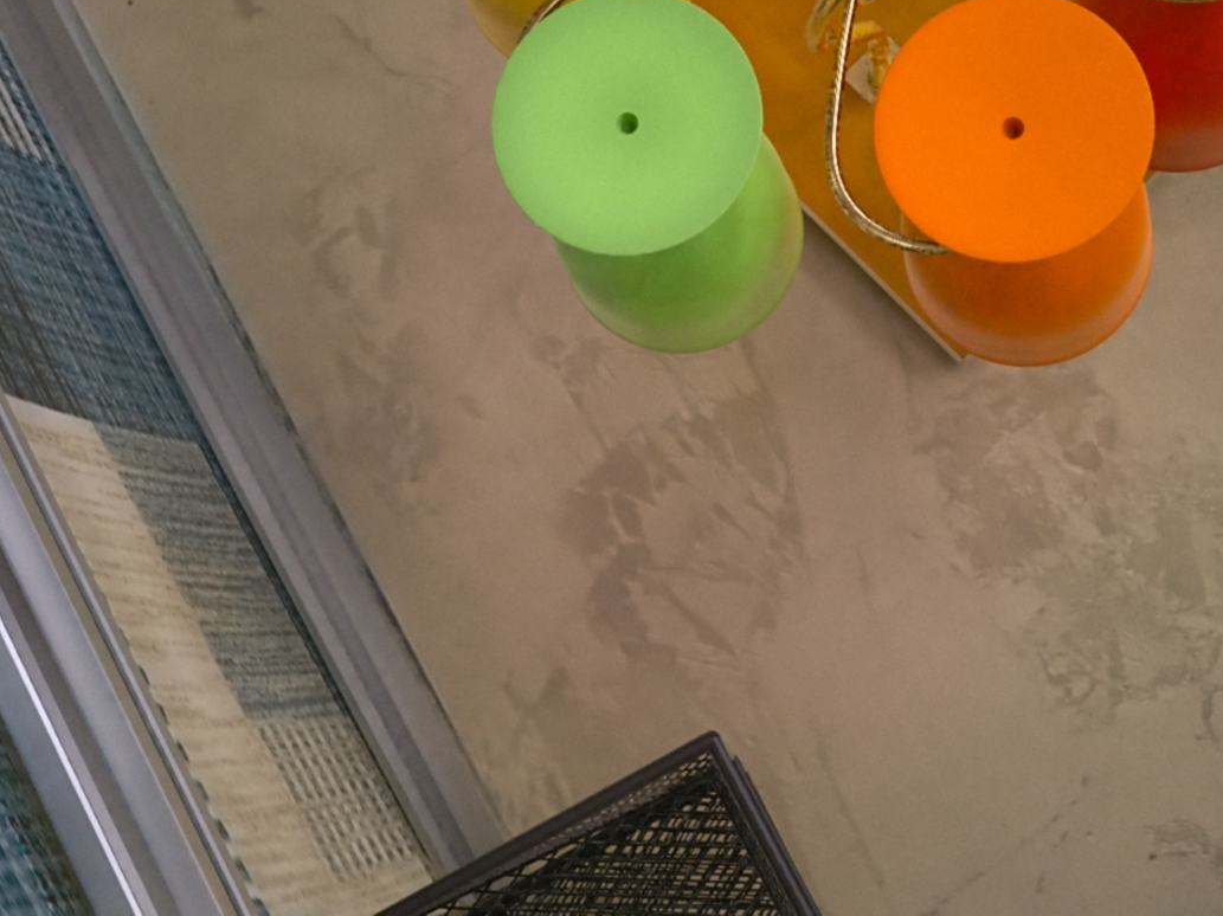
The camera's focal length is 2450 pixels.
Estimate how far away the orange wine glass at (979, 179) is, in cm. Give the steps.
Actual size ≈ 6.9 cm
Edges: (883, 179), (1142, 179)
Apparent size = 1142 - 883 = 259 px
Depth = focal length × actual size / apparent size = 2450 × 6.9 / 259 = 65.3 cm
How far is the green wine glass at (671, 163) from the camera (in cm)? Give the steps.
Actual size ≈ 6.9 cm
Edges: (526, 215), (762, 132)
Apparent size = √((762 - 526)² + (215 - 132)²) = 250 px
Depth = focal length × actual size / apparent size = 2450 × 6.9 / 250 = 67.6 cm
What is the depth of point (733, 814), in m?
0.659
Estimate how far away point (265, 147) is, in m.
1.045
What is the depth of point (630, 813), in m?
0.661
